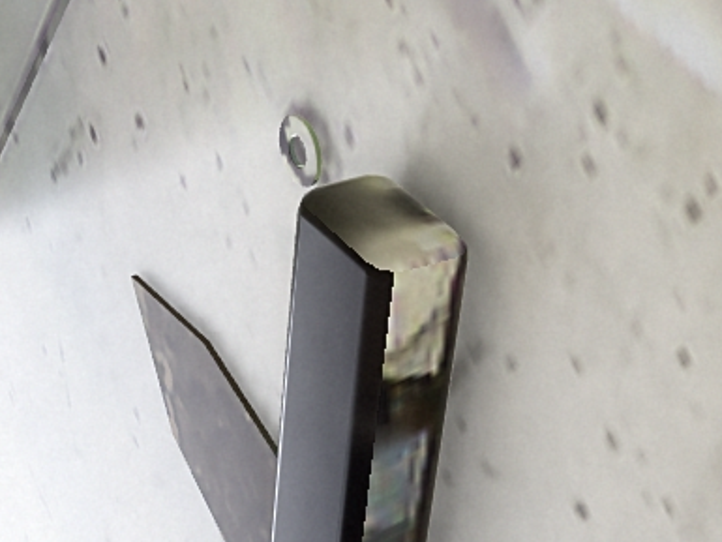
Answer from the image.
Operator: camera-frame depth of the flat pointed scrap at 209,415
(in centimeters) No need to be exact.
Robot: Roughly 48 centimetres
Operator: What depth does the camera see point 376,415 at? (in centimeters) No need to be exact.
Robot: Roughly 36 centimetres
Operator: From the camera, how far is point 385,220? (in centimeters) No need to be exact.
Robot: Roughly 35 centimetres
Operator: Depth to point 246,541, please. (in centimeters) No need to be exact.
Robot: Roughly 48 centimetres
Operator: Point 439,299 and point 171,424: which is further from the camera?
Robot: Point 171,424
